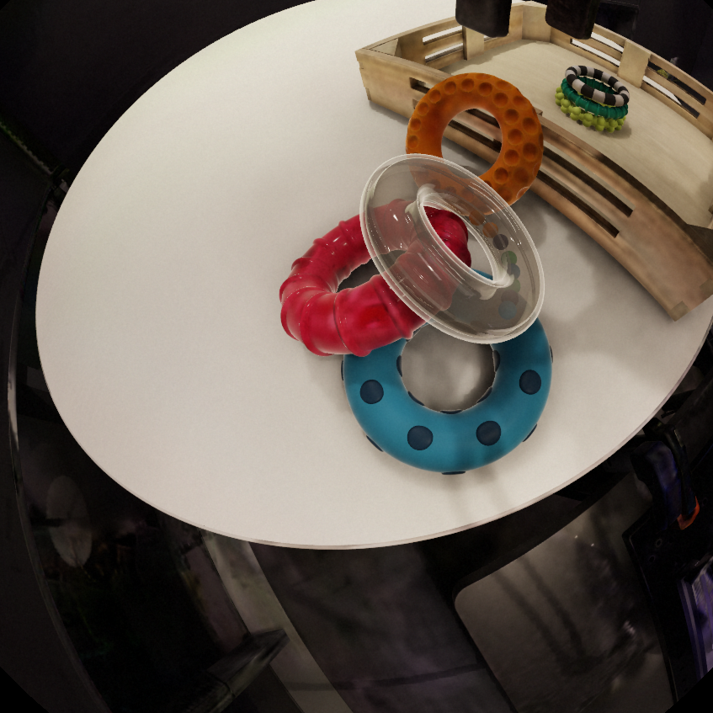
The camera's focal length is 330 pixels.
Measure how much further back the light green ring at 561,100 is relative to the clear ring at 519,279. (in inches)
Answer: 2.9 inches
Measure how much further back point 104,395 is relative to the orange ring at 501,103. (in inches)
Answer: 3.4 inches
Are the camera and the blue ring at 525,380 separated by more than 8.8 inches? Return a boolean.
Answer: false
